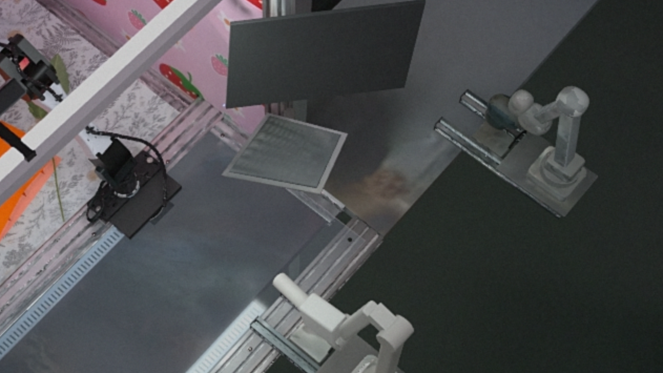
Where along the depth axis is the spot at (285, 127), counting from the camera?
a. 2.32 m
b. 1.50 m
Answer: a
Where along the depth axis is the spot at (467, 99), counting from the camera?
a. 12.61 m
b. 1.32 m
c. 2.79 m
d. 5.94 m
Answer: c
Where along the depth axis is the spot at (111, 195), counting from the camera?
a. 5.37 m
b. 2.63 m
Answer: b
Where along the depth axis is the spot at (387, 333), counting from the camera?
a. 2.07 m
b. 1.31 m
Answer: a
